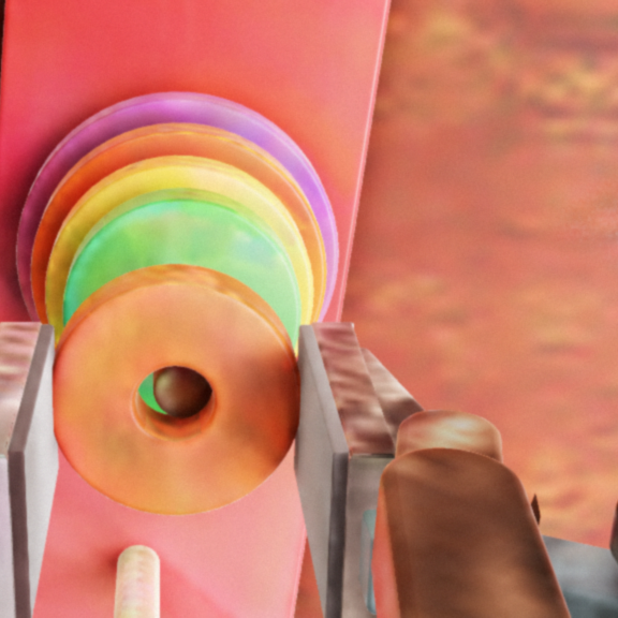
The physical width of the orange hanoi block seen at 208,308 comes out to 0.029 m.
The distance from the camera to the orange hanoi block seen at 208,308 is 0.151 m.
